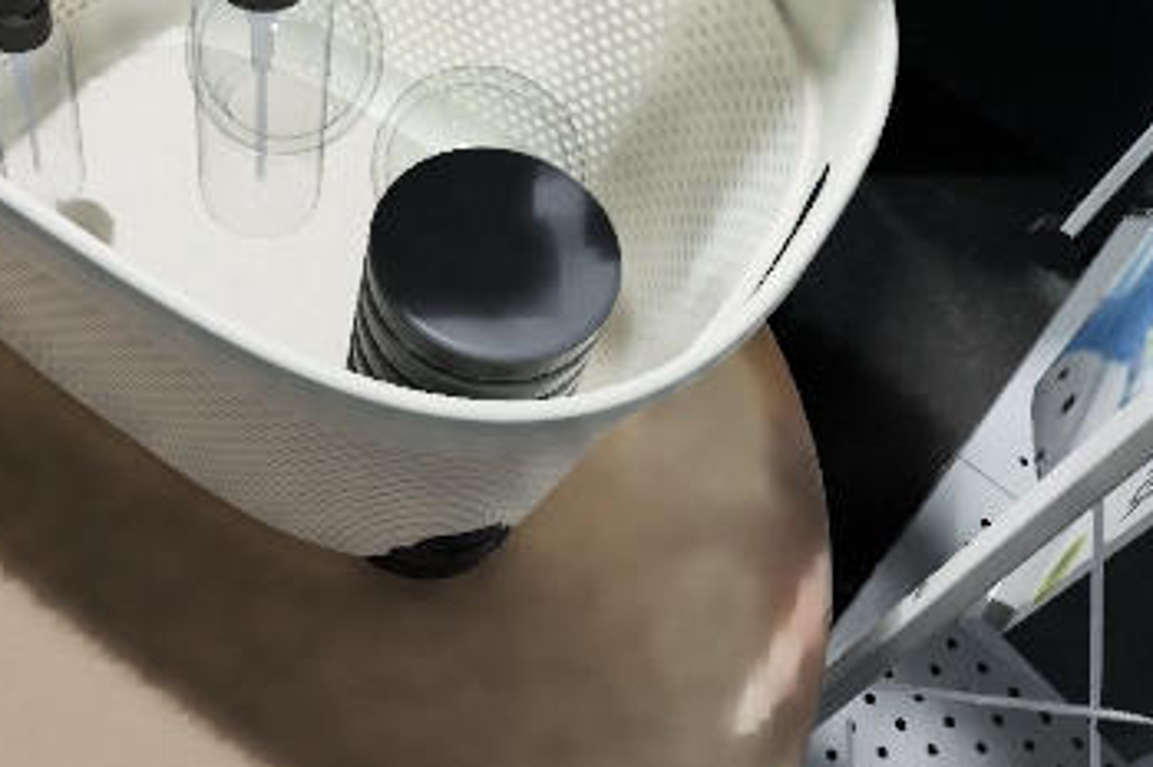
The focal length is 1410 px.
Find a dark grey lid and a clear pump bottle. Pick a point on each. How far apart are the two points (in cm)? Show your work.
Dark grey lid: pixel (447, 282), depth ≈ 41.5 cm
Clear pump bottle: pixel (265, 41), depth ≈ 37.9 cm
Offset in the image plane ≈ 8.2 cm
Depth offset = 41.5 − 37.9 = 3.6 cm
Distance = √(offset in the image plane² + depth offset²) = √(8.2² + 3.6²) = 9.0 cm
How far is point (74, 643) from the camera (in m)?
0.515
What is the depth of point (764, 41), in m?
0.517
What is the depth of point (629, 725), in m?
0.527
